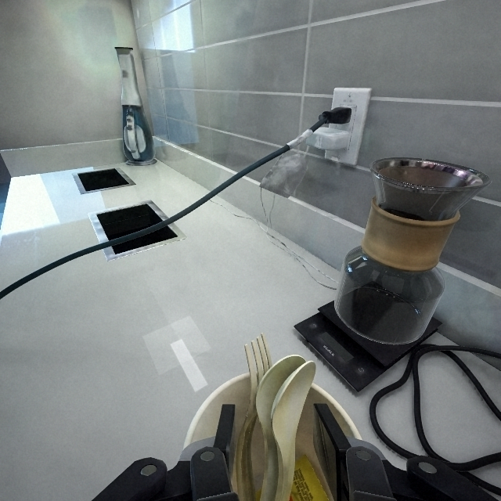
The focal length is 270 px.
- How far apart sideways are the gripper tips and the black power cord at (473,464), and in what direction, in mm? Tell me briefly.
- About 202 mm to the right.
- How far apart sideways are the gripper tips and the power cable at (120,240), and in what direction, in mm? Tell me briefly.
- About 203 mm to the left.
- How far apart sideways are the gripper tips and the point at (261,416), and in what direction, in mm? Tell me briefly.
- About 6 mm to the left.
- How far apart sideways are the gripper tips and the black scale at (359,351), and in what direction, in mm? Tell me briefly.
- About 136 mm to the right.
- How far apart sideways are the gripper tips and the white charger at (340,140), and in what direction, in mm? Tell me briefly.
- About 134 mm to the right.
- How far apart sideways are the gripper tips and the cream fork at (242,478), and in what direction, in mm? Tell me briefly.
- About 17 mm to the left.
- Does the glass coffee carafe at (373,280) lie closer than 100 mm to the tips of the claw?
- No.
- If I want the jaws centered on the black power cord at (473,464) vertically in the wrist view, how far up or down do I go, in mm? Answer in a sentence.
- It's 110 mm down.
